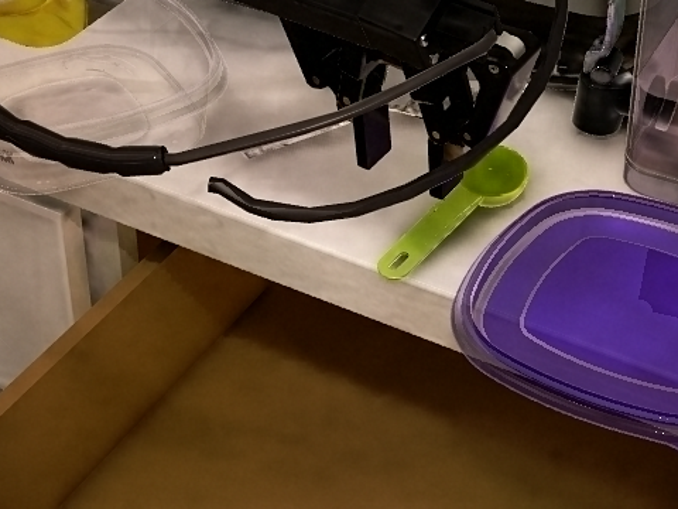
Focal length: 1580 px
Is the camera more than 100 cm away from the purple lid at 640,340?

no

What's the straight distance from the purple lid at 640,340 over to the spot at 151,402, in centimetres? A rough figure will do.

37 cm

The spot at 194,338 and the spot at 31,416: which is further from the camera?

the spot at 194,338

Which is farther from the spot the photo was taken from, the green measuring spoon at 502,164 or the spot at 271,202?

the green measuring spoon at 502,164

